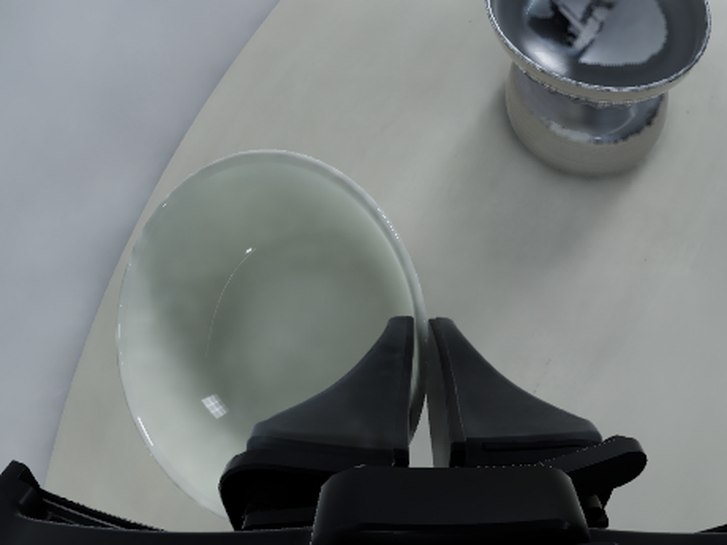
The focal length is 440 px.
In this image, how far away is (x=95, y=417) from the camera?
0.496 m

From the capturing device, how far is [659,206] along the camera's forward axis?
0.928 ft

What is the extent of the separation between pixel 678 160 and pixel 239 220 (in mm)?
323

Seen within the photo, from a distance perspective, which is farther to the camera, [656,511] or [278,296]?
[656,511]

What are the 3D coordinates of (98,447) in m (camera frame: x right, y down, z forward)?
(-0.361, 0.232, 0.491)

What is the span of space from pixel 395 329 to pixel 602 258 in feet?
0.843

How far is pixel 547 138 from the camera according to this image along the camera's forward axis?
0.289 metres

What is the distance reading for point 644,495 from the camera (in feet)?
0.856

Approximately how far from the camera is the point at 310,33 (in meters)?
0.427

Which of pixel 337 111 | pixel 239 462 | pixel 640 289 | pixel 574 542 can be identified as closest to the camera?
pixel 574 542

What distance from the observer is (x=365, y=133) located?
385 millimetres

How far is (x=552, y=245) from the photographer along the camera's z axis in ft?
1.028

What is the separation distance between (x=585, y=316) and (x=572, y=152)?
122mm

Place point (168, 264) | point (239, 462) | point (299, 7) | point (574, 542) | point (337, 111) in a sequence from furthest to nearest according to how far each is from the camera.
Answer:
point (299, 7) → point (337, 111) → point (168, 264) → point (239, 462) → point (574, 542)

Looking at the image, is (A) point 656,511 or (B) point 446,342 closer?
(B) point 446,342

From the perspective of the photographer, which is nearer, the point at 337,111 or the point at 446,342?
the point at 446,342

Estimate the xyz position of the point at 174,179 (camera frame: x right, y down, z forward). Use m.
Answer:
(-0.220, -0.106, 0.474)

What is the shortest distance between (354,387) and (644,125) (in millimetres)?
289

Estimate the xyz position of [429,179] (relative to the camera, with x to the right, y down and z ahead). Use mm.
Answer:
(54, -77, 357)

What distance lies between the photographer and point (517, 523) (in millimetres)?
26

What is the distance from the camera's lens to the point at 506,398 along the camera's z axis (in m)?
0.071

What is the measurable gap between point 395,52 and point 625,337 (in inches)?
12.69

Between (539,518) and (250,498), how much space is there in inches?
1.66
